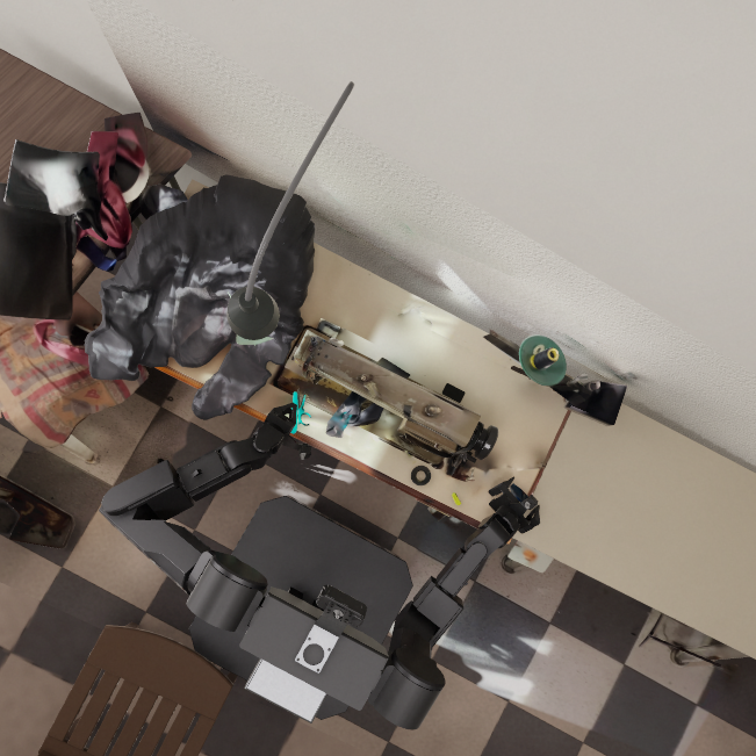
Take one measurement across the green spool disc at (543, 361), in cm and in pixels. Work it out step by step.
Real size ~ 14.3 cm
Opposite edges: (523, 341), (561, 379)
Apparent size = sqrt((561 - 523)**2 + (379 - 341)**2) = 54 px
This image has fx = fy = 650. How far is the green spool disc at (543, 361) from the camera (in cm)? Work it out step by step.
Distance = focal length * real size / apparent size = 650 * 14.3 / 54 = 172.1 cm
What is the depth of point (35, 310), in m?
1.657
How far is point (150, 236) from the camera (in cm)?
161.3
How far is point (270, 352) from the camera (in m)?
1.710
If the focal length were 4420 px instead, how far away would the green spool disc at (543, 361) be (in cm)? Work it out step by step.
Distance = focal length * real size / apparent size = 4420 * 14.3 / 54 = 1170.5 cm
